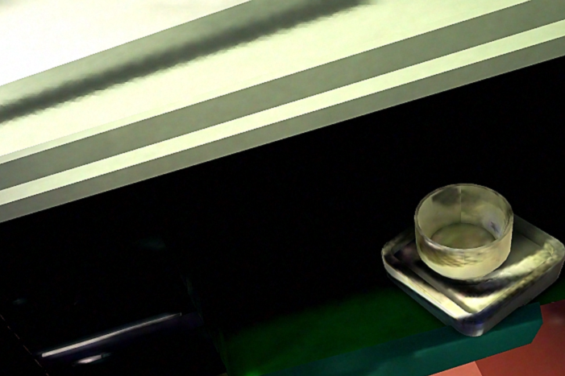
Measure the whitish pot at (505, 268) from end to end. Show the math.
True size ~ 17.9 cm
Endpoints: (415, 212), (527, 303)
Size in pixels = sqrt((527 - 415)**2 + (303 - 212)**2) = 144 px
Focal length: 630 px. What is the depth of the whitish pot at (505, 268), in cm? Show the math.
Depth = focal length * true size / size in pixels = 630 * 17.9 / 144 = 78.3 cm
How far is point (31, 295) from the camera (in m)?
0.700
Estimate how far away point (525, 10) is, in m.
0.528
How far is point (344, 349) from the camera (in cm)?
83.6
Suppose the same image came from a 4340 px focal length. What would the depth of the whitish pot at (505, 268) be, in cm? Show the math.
Depth = focal length * true size / size in pixels = 4340 * 17.9 / 144 = 539.5 cm
